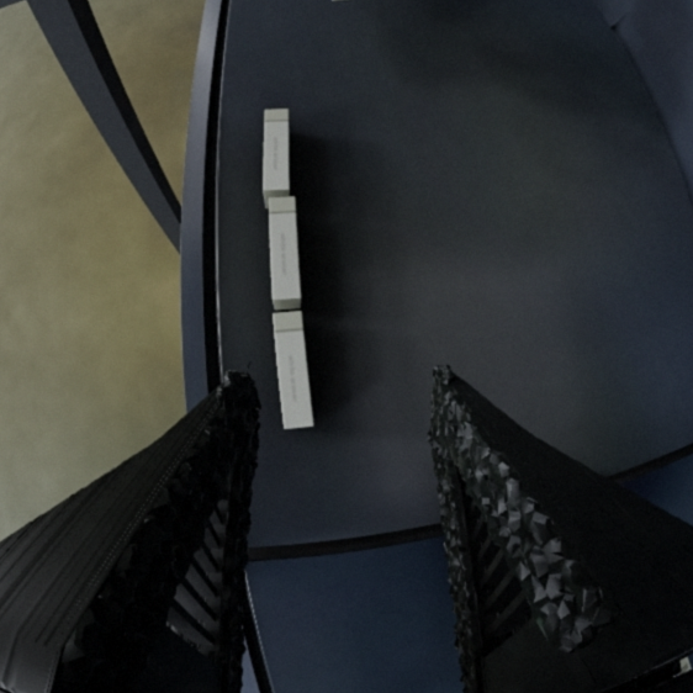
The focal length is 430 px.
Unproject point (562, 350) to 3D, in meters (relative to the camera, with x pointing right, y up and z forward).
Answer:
(0.100, -0.004, 0.185)

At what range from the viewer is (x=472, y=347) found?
0.18 m

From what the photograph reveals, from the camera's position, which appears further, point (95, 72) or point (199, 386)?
point (95, 72)

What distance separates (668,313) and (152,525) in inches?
10.07

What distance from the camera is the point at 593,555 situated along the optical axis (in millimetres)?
37

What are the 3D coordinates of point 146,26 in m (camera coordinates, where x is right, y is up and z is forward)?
(-0.737, 1.110, 1.128)

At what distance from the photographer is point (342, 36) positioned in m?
0.20

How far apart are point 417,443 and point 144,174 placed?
24.65 inches

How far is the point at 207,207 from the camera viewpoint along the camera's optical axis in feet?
0.63

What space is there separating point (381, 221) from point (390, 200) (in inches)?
0.45

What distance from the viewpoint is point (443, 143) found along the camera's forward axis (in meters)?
0.19

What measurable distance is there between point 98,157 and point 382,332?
4.165 ft

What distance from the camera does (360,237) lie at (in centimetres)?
18.1

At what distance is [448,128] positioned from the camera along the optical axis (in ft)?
0.64

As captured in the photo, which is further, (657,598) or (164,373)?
(164,373)

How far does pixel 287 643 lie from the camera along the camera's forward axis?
153 mm

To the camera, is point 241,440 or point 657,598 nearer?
point 657,598
